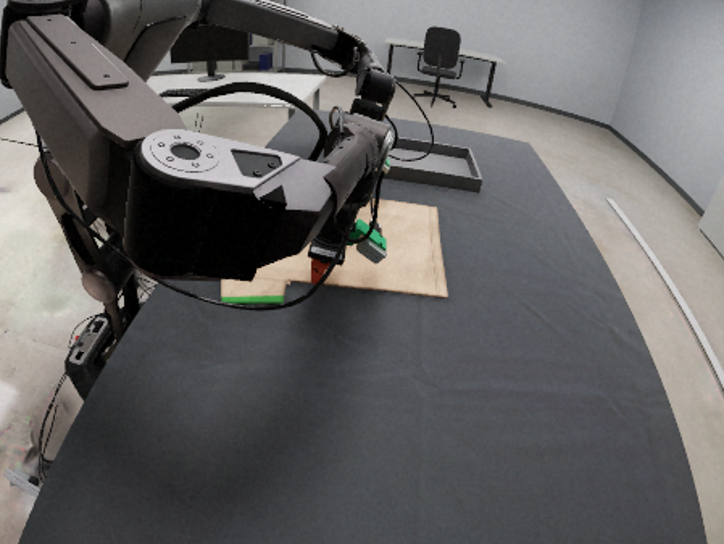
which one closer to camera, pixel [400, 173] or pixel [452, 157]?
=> Pixel [400, 173].
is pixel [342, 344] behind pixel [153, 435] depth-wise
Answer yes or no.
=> Yes.
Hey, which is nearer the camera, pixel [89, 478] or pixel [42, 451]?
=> Pixel [89, 478].
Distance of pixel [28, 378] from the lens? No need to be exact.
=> About 126 centimeters.
